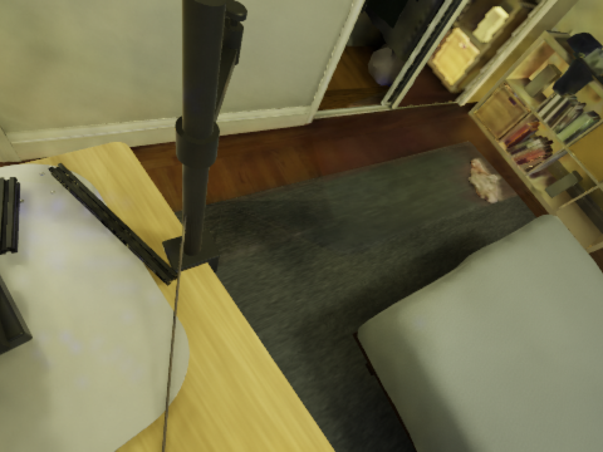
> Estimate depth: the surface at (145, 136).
59.4 inches
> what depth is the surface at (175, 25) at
45.6 inches
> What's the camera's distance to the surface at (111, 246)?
21.6 inches
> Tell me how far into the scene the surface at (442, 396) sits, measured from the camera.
32.2 inches
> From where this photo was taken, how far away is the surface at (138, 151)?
60.2 inches
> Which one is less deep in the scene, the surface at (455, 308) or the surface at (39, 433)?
The surface at (39, 433)
